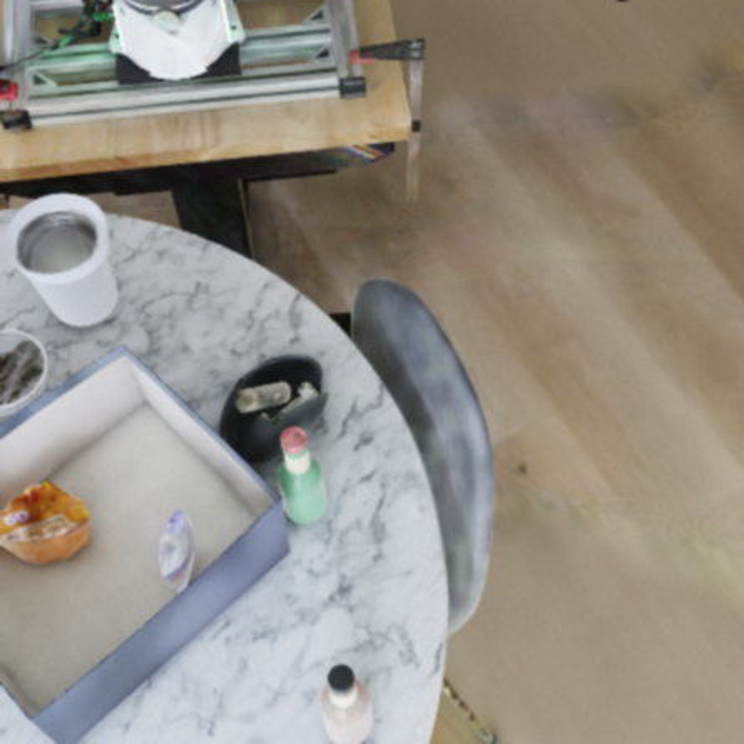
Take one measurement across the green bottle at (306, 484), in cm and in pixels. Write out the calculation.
Real size ≈ 4.6 cm
Edge pixels: (280, 490), (324, 480)
Size in the image = √((324 − 280)² + (490 − 480)²) = 45 px
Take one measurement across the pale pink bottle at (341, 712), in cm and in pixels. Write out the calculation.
Real size ≈ 4.6 cm
Edge pixels: (322, 717), (370, 706)
Size in the image = √((370 − 322)² + (717 − 706)²) = 49 px
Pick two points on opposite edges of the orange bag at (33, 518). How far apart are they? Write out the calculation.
Real size ≈ 9.1 cm
Edge pixels: (8, 503), (81, 547)
Size in the image = √((81 − 8)² + (547 − 503)²) = 85 px
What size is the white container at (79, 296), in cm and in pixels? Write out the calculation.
Real size ≈ 16.0 cm
Edge pixels: (30, 204), (115, 306)
Size in the image = √((115 − 30)² + (306 − 204)²) = 133 px
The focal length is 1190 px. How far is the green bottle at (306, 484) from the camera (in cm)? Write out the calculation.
Depth = focal length × real size ÷ size in the image = 1190 × 4.6 ÷ 45 = 121.6 cm
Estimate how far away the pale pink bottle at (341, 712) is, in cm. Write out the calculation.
Depth = focal length × real size ÷ size in the image = 1190 × 4.6 ÷ 49 = 111.7 cm
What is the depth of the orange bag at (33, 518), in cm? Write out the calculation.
Depth = focal length × real size ÷ size in the image = 1190 × 9.1 ÷ 85 = 127.4 cm
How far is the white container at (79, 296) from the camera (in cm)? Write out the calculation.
Depth = focal length × real size ÷ size in the image = 1190 × 16.0 ÷ 133 = 143.2 cm
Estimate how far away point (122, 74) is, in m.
1.632
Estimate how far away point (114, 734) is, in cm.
120.1
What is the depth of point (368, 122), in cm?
167.4
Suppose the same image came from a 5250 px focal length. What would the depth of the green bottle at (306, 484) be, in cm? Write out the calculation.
Depth = focal length × real size ÷ size in the image = 5250 × 4.6 ÷ 45 = 536.7 cm
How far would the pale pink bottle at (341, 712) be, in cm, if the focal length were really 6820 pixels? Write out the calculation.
Depth = focal length × real size ÷ size in the image = 6820 × 4.6 ÷ 49 = 640.2 cm
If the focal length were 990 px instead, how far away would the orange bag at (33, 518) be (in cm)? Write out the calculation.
Depth = focal length × real size ÷ size in the image = 990 × 9.1 ÷ 85 = 106.0 cm
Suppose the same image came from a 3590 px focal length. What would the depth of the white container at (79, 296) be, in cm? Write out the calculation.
Depth = focal length × real size ÷ size in the image = 3590 × 16.0 ÷ 133 = 431.9 cm
